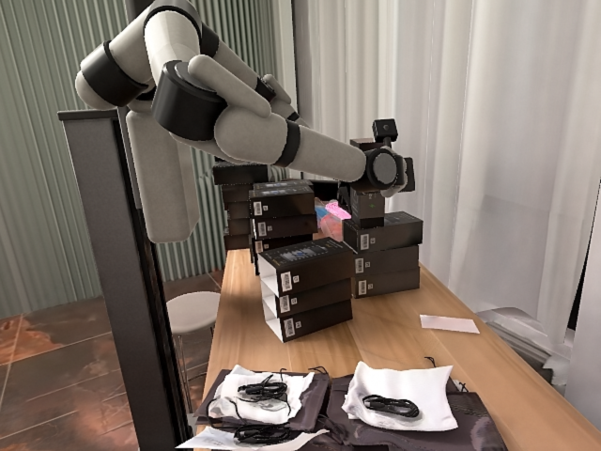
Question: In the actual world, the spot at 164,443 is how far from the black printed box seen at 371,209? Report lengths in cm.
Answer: 84.6

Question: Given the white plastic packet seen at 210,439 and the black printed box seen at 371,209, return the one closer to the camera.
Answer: white plastic packet

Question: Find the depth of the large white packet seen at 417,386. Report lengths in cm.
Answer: 60.2

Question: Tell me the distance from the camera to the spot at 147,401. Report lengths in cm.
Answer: 101.1

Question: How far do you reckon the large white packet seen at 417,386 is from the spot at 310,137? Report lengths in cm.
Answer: 41.5

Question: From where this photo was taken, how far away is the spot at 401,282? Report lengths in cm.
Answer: 100.2

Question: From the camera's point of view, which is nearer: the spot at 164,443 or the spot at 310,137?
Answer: spot at 310,137

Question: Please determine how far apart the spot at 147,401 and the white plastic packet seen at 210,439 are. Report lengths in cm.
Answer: 55.5

